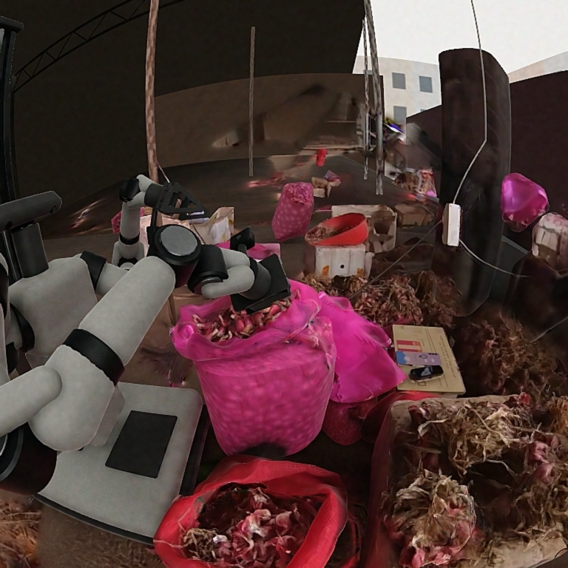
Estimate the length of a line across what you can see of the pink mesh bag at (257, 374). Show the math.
True size ≈ 32.0 cm
Edge pixels: (201, 388), (336, 355)
Apparent size = sqrt((336 - 201)^2 + (388 - 355)^2) = 139 px
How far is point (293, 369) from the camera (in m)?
0.570
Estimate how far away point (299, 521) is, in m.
0.383
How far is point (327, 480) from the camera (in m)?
0.465
